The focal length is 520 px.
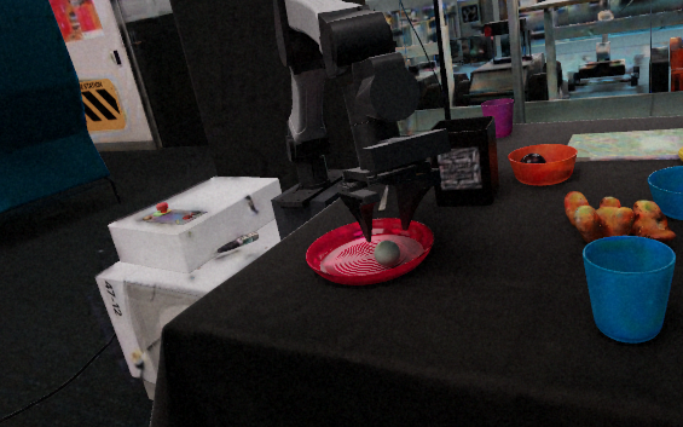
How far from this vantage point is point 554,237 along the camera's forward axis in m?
0.71

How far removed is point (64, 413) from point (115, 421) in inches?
7.46

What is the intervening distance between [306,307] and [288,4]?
43.9 centimetres

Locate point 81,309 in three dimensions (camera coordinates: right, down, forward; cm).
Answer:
(-102.5, 37.5, 210.8)

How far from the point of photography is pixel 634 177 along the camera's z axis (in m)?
0.85

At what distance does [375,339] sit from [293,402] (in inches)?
4.64

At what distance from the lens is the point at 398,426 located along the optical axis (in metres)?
0.53

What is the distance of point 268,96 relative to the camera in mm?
2153

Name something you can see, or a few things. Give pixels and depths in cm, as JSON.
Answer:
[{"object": "orange bowl", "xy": [532, 172], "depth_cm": 87.4}, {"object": "blue cup", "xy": [641, 304], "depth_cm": 45.1}]

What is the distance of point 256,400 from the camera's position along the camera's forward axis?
621mm

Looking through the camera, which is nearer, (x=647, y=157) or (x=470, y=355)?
(x=470, y=355)

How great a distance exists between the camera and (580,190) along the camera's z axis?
2.765 feet

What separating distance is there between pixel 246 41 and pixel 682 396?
2.00 metres

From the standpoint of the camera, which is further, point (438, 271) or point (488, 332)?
point (438, 271)

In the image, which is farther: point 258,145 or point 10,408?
point 258,145

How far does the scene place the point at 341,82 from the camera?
7.314 feet

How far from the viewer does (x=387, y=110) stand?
0.54 m

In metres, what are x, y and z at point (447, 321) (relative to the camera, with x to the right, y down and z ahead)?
(0.118, 0.119, 0.574)
